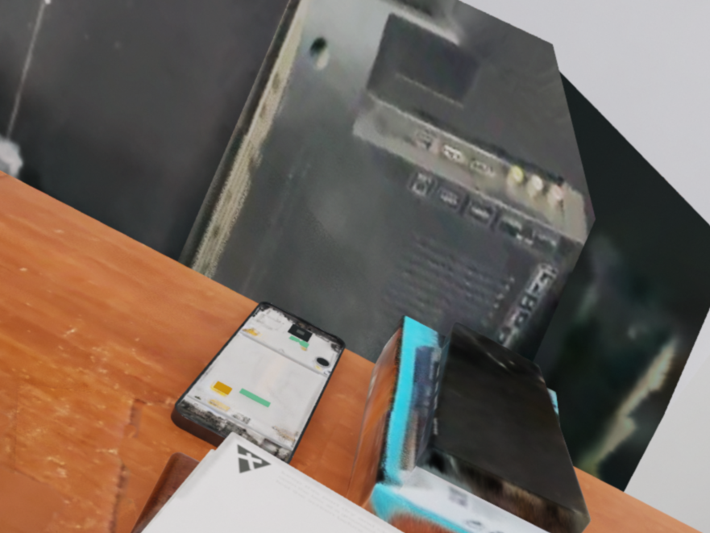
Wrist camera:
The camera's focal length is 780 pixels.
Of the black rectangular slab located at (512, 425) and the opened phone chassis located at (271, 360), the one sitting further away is the opened phone chassis.
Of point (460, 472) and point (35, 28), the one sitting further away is point (35, 28).
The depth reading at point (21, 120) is 568 mm.
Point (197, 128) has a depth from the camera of 545 mm.
